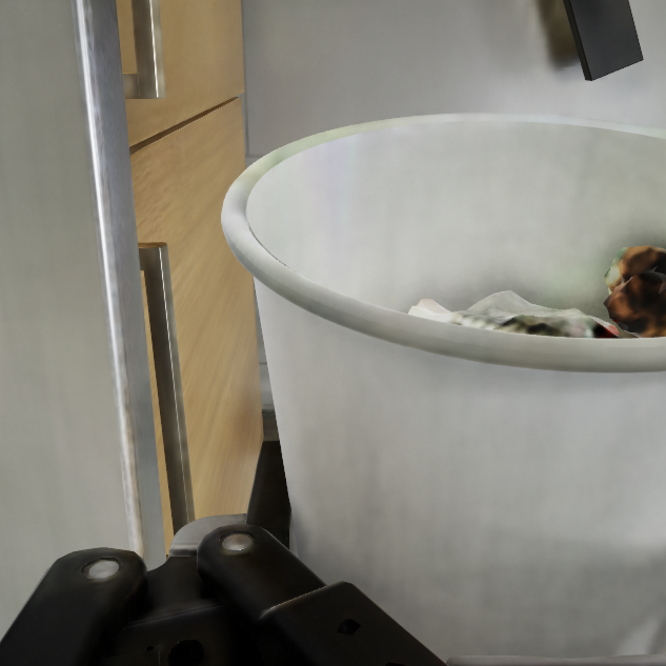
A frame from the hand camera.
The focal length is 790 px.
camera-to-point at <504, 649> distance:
10.9 cm
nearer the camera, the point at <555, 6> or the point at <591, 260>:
The point at <591, 260>
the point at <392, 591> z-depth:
11.1 cm
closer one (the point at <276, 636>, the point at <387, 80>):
The point at <276, 636>
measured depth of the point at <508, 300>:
15.1 cm
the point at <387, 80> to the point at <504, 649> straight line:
101.2 cm
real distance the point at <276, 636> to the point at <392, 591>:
2.2 cm
